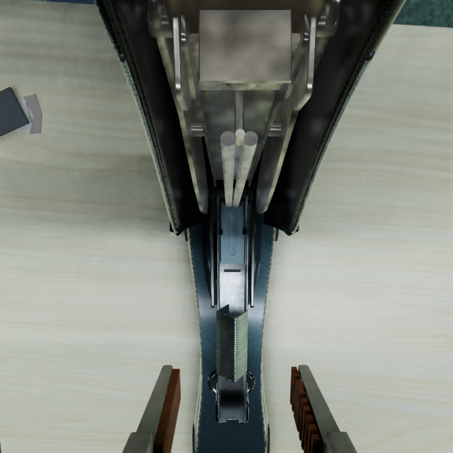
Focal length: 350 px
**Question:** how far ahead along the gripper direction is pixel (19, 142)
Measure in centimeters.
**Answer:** Around 7.4 centimeters forward.

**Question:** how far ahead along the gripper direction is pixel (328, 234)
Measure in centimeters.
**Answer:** Around 7.4 centimeters forward.

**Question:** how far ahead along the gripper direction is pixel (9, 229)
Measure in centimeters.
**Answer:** Around 7.5 centimeters forward.

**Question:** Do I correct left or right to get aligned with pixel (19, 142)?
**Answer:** It's left for pixel (19, 142).

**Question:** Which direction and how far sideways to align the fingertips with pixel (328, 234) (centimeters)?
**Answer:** 5.6 centimeters to the right, approximately.

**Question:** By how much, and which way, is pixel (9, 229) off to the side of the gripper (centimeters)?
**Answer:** Around 13.2 centimeters to the left.

